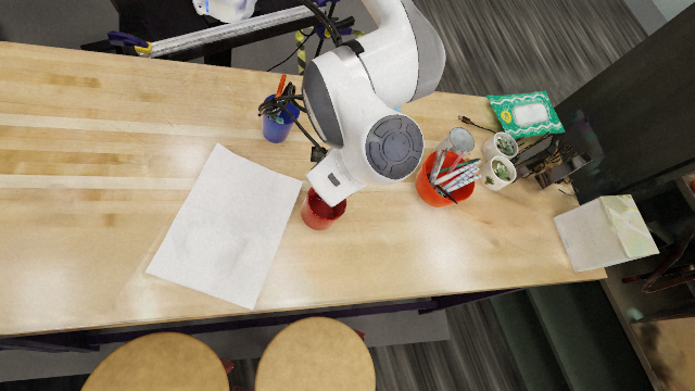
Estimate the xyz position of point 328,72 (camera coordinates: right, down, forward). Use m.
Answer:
(-0.021, -0.138, 0.422)

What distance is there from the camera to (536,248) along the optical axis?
3.312 ft

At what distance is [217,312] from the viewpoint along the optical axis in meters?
0.702

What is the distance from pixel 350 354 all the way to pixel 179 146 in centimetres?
71.4

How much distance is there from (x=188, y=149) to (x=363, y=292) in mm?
487

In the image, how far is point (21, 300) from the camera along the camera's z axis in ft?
2.024

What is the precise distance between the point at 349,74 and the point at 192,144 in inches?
20.59

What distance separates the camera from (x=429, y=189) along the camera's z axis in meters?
0.889

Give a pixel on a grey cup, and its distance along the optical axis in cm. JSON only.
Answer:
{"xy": [463, 137], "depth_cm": 98.8}

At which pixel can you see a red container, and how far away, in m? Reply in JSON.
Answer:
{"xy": [427, 189], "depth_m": 0.897}

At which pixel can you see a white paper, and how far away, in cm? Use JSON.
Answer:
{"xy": [239, 197], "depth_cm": 80.2}

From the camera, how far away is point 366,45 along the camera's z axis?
43.4 cm

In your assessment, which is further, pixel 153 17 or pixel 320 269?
pixel 153 17

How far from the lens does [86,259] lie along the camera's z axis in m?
0.670

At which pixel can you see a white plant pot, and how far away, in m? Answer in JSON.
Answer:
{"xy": [496, 141], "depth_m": 1.063}

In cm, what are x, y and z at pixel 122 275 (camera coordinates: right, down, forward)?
(-40.6, 14.4, 67.7)

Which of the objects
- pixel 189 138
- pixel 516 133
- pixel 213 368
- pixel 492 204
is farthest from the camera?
pixel 516 133

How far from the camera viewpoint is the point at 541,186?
1.104 meters

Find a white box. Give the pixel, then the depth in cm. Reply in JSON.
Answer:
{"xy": [613, 232], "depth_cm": 91.5}

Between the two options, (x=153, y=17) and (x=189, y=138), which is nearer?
(x=189, y=138)

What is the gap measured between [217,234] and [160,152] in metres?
0.216

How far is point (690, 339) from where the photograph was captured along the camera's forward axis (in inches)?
46.48
